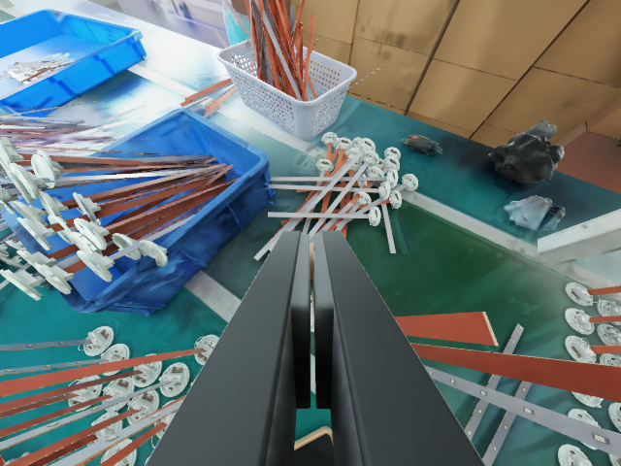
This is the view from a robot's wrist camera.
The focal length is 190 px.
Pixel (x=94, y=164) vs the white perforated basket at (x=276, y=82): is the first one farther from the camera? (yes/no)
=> no
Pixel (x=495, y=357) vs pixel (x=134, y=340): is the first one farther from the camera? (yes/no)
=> no
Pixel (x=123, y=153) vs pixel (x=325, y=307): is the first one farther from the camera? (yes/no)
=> yes
